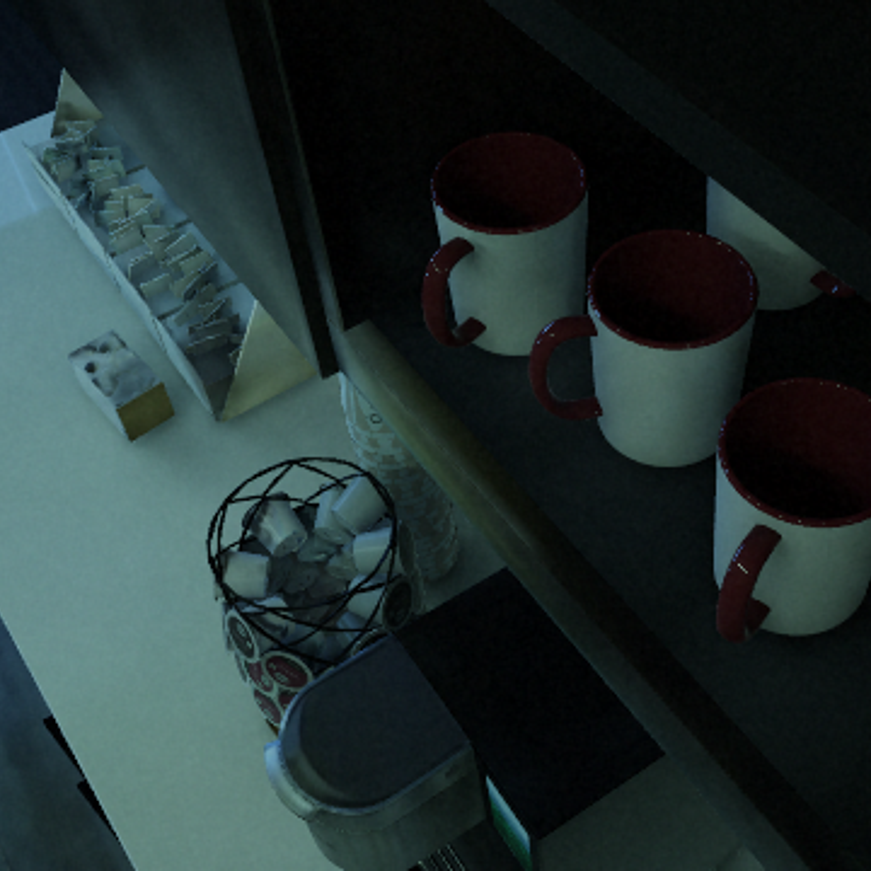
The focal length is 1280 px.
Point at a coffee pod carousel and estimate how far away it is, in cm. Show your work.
Position in the image: (279, 615)
Edge pixels: (225, 638), (394, 497)
Apparent size = sqrt((394 - 225)^2 + (638 - 497)^2) = 220 px
Real size: about 19.5 cm
Distance = focal length * real size / apparent size = 1280 * 19.5 / 220 = 113.5 cm
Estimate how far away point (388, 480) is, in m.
1.248
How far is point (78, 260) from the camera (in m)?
1.733
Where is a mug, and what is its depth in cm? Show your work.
Position in the image: (654, 414)
Edge pixels: (603, 435), (714, 237)
Apparent size = sqrt((714 - 603)^2 + (435 - 237)^2) = 227 px
Real size: about 11.7 cm
Distance = focal length * real size / apparent size = 1280 * 11.7 / 227 = 66.0 cm
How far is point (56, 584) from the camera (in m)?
1.401
